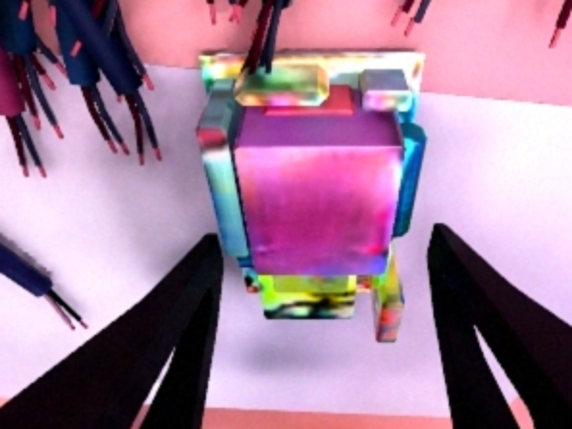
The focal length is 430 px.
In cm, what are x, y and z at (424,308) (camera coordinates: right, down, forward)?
(5.5, 3.7, 16.7)

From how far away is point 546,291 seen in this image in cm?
15.5

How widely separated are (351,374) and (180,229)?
118 mm

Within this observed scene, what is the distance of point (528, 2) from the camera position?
8.6 centimetres

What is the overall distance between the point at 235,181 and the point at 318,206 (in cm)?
1.9

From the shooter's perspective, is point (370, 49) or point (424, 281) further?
point (424, 281)

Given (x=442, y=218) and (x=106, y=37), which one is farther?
(x=442, y=218)

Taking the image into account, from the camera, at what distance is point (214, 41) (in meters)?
0.097

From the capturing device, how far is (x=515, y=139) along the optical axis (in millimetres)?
109

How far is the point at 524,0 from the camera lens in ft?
0.281

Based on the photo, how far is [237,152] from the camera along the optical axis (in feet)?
0.279

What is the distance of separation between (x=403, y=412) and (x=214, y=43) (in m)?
0.221

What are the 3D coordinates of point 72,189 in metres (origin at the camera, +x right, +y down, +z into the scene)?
(-0.061, -0.007, 0.130)

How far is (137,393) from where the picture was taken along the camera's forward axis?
7.6 cm

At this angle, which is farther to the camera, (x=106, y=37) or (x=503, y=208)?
(x=503, y=208)

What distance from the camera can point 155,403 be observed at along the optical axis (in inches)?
4.27

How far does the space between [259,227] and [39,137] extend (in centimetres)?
6.5
